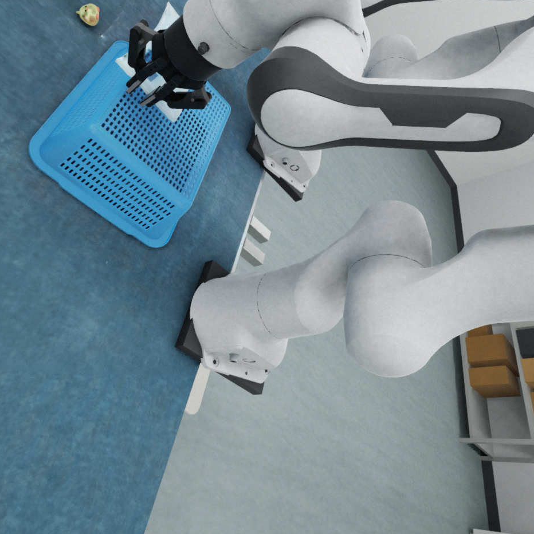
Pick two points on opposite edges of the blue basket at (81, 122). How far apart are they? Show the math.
Physical size ≈ 26.0 cm
Edge pixels: (72, 91), (201, 181)
Size in pixels = √((201 - 72)² + (181 - 91)²) = 157 px
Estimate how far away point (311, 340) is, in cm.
223.4
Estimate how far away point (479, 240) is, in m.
0.494
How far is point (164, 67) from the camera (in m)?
0.528
